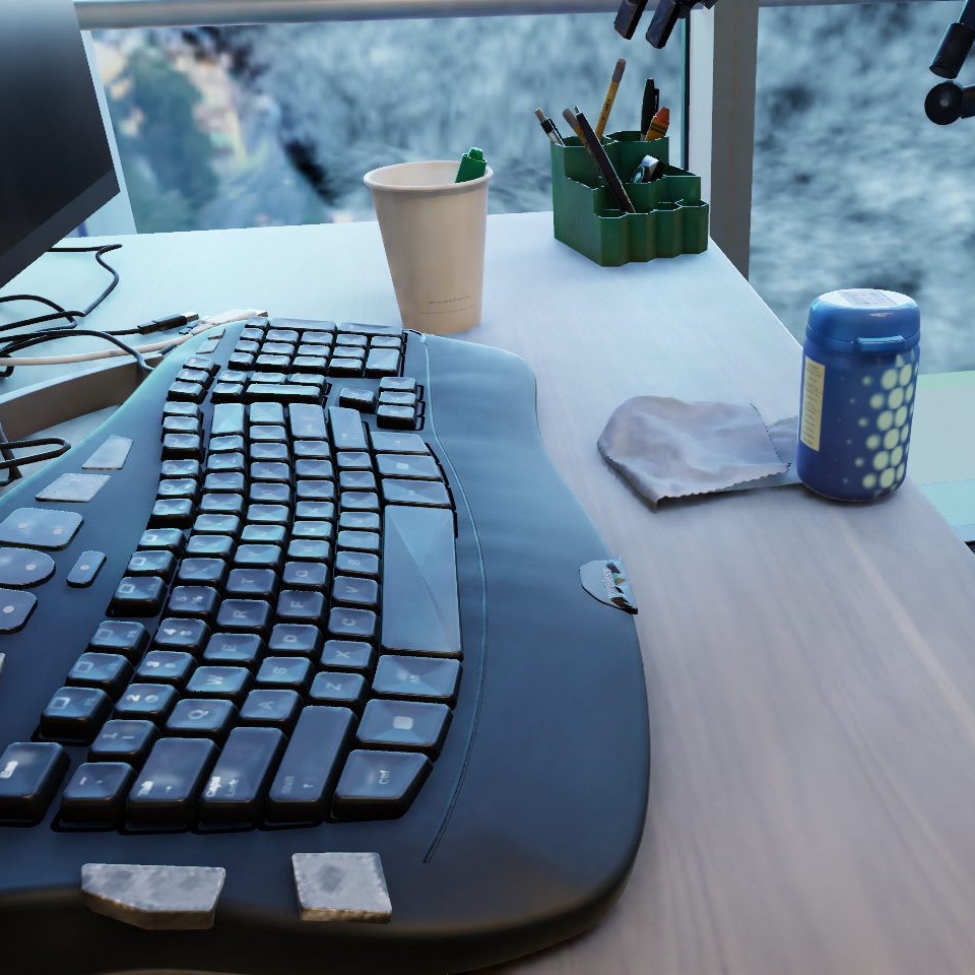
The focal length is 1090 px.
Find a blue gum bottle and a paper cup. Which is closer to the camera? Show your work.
Blue gum bottle: pixel (841, 425), depth ~ 52.9 cm
Paper cup: pixel (428, 255), depth ~ 74.8 cm
Compare the depths: 52.9 < 74.8
Closer: blue gum bottle
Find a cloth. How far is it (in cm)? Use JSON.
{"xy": [678, 433], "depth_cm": 60.3}
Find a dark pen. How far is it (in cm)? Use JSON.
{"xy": [593, 141], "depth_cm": 89.3}
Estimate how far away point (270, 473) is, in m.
0.489
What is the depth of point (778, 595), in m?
0.481
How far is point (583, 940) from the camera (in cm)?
32.3
